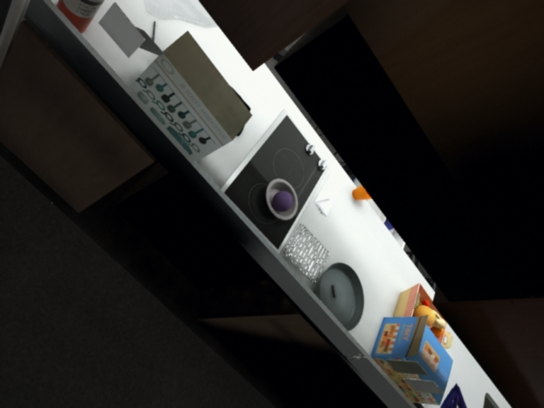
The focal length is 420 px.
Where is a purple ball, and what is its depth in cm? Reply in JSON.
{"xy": [280, 200], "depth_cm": 143.1}
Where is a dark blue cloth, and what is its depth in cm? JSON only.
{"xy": [451, 404], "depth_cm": 192.6}
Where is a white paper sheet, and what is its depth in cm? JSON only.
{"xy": [333, 190], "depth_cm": 172.9}
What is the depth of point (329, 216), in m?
1.678
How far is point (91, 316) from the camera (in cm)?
183.1
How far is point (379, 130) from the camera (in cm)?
81.5
